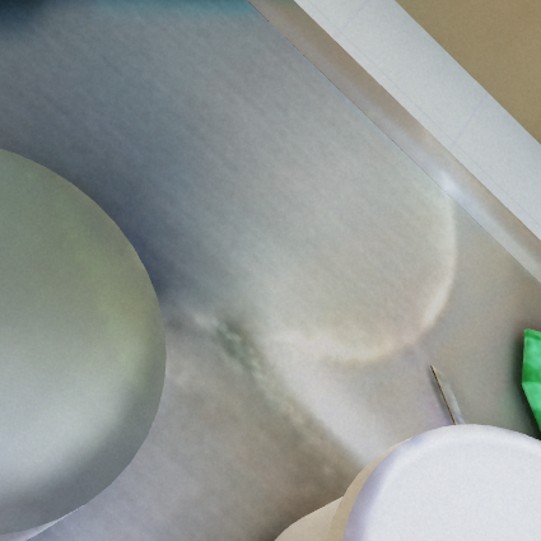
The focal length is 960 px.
Camera distance of the point at x=377, y=525? No need to be exact.

29 centimetres

Determine whether the point at x=126, y=330 is positioned at a distance of less than 70 centimetres from the camera. True or false?

true

How far does the camera sit from the point at x=10, y=509? No need to be exact.

27 centimetres

Camera distance of the point at x=413, y=504? No need to be exact.

30 centimetres

How much distance separates the camera from the point at x=68, y=405? No need to be exact.

29 centimetres

From where this photo was taken, how far away is the point at x=63, y=400? No need to be exact.

29 centimetres

From where this photo was taken, how far away is the point at x=155, y=329? No need to be exact.

32 centimetres

Now find how far the point at x=377, y=525 is from the point at x=63, y=400. No need to be exact.

10 centimetres

